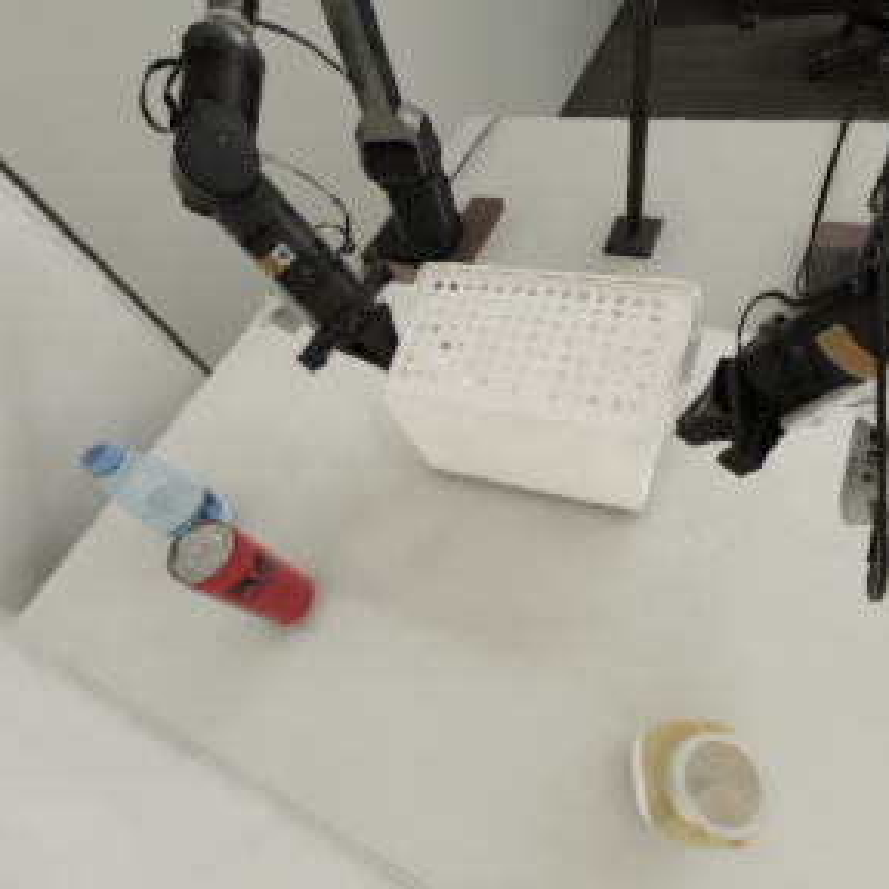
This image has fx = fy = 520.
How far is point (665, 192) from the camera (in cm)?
82.3
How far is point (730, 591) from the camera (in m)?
0.460
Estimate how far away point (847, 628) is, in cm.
42.8
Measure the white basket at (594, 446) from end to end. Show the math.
Physical size ≈ 26.1 cm
Edges: (401, 342), (678, 400)
Apparent size = √((678 - 401)² + (400 - 342)²) = 283 px
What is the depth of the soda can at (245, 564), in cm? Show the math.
Physical size ≈ 5.7 cm
Edges: (226, 604), (258, 540)
Apparent size = √((258 - 226)² + (604 - 540)²) = 72 px
Distance = focal length · physical size / apparent size = 520 · 5.7 / 72 = 41.2 cm
